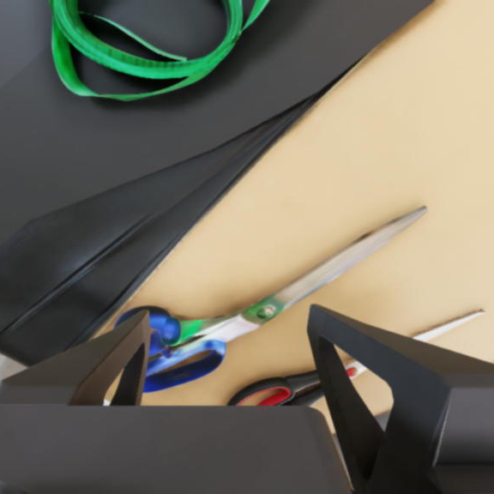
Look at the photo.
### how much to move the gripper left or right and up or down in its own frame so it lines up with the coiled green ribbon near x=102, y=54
left 5.4 cm, up 10.6 cm

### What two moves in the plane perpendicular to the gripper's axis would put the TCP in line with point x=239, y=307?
right 1.7 cm, down 5.8 cm

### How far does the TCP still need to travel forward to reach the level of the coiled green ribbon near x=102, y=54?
about 4.1 cm

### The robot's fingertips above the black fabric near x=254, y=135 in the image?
no

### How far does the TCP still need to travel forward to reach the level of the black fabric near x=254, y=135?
about 7.0 cm

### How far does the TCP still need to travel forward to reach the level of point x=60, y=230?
about 7.6 cm

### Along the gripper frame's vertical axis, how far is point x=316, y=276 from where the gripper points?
down 2.4 cm

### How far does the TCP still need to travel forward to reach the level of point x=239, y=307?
about 9.8 cm

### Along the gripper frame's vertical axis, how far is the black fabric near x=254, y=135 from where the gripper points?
up 7.0 cm

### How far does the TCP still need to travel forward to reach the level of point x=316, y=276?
about 8.3 cm

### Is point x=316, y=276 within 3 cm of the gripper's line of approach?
no

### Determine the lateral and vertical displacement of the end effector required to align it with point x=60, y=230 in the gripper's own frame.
left 10.0 cm, up 1.3 cm

